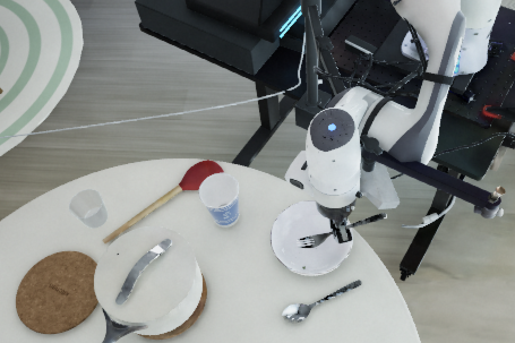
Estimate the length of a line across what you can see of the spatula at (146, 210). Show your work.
Real size ≈ 32.4 cm
Edge pixels: (103, 240), (217, 163)
Size in the image = sqrt((217 - 103)^2 + (240 - 163)^2) = 138 px
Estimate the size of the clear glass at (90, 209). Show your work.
Real size ≈ 9.2 cm
Edge pixels: (75, 194), (104, 222)
Size in the image = sqrt((104 - 75)^2 + (222 - 194)^2) = 40 px
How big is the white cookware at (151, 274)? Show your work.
Real size ≈ 20.1 cm
Edge pixels: (95, 274), (195, 274)
Size in the image = 195 - 95 = 100 px
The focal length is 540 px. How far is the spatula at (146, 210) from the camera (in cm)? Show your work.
Depth = focal length * real size / size in the image = 540 * 32.4 / 138 = 126.8 cm
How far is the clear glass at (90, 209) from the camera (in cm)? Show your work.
Depth = focal length * real size / size in the image = 540 * 9.2 / 40 = 124.2 cm
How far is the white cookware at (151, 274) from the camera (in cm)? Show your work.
Depth = focal length * real size / size in the image = 540 * 20.1 / 100 = 108.5 cm
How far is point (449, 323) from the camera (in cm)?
186.0
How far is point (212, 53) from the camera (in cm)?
152.8
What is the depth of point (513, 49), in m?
1.476
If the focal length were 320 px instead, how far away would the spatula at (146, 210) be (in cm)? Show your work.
Depth = focal length * real size / size in the image = 320 * 32.4 / 138 = 75.1 cm
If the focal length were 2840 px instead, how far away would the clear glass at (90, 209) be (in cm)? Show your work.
Depth = focal length * real size / size in the image = 2840 * 9.2 / 40 = 653.2 cm
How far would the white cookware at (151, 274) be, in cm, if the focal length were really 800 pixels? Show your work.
Depth = focal length * real size / size in the image = 800 * 20.1 / 100 = 160.8 cm
